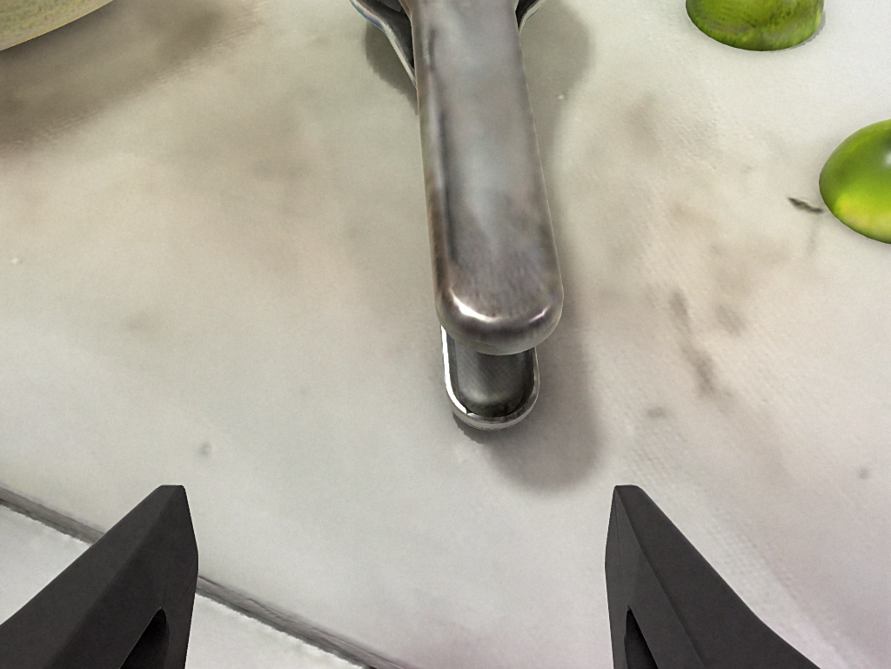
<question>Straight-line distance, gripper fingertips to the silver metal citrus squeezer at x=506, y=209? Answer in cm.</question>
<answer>10.6cm.</answer>
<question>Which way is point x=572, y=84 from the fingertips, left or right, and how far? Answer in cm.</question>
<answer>Right 4.6cm.</answer>
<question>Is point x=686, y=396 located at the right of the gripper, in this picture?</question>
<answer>Yep.</answer>
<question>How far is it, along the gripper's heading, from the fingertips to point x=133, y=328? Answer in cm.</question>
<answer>12.6cm.</answer>
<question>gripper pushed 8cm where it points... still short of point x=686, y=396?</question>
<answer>Yep.</answer>
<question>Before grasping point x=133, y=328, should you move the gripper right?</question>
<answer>Nope.</answer>
